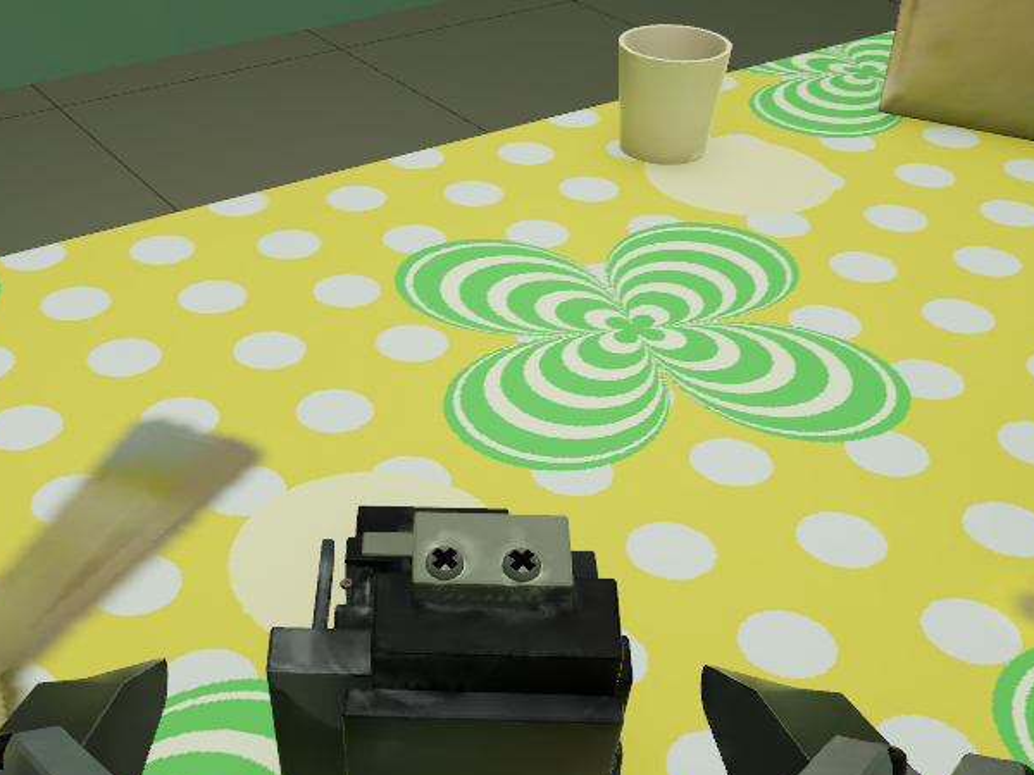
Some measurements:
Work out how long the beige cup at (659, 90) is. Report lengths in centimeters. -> Approximately 6.6 centimeters.
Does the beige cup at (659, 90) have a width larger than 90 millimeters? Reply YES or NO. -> NO.
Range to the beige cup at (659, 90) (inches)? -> Approximately 23.8 inches.
